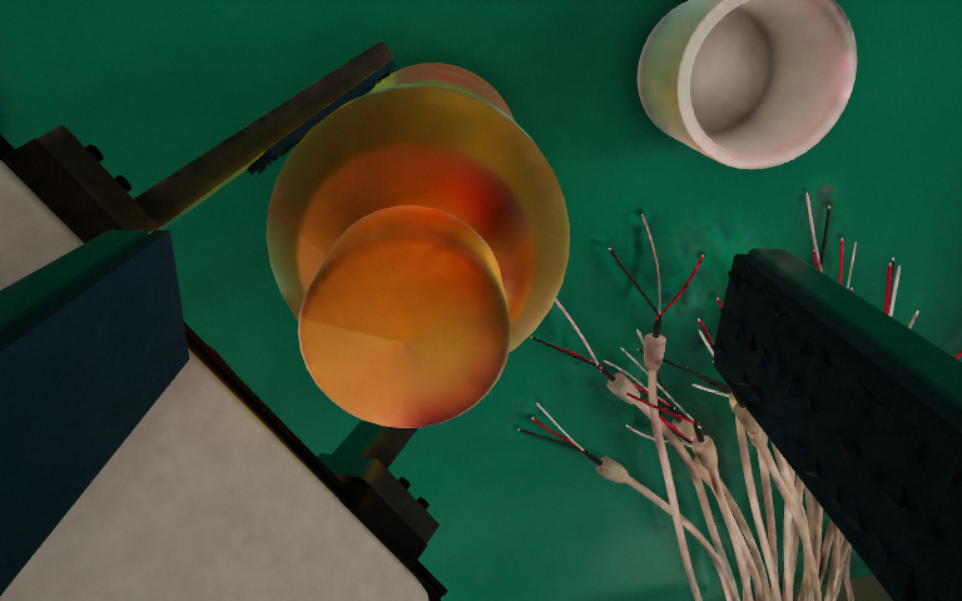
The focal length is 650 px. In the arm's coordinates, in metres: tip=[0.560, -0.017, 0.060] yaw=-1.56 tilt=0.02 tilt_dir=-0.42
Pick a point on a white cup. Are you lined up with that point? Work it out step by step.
White cup: pixel (707, 75)
Spot straight below the gripper: (453, 294)
Error right in the image ≈ 0.111 m
Error up in the image ≈ 0.028 m
Image right, in the arm's axes = (cos(yaw), sin(yaw)) = (cos(-1.56), sin(-1.56)) = (0.011, -1.000)
Image up, in the arm's axes = (-sin(yaw), cos(yaw)) = (1.000, 0.011)
Move = error right × image right + error up × image up = 0.111 × (0.011, -1.000) + 0.028 × (1.000, 0.011) = (0.029, -0.111) m
Goal = tip + move = (0.560, -0.017) + (0.029, -0.111) = (0.589, -0.128) m
Length of the move = √(0.029² + (-0.111)²) = 0.115 m
Lined up (within 0.02 m)? 0.115 ≥ 0.02, so no
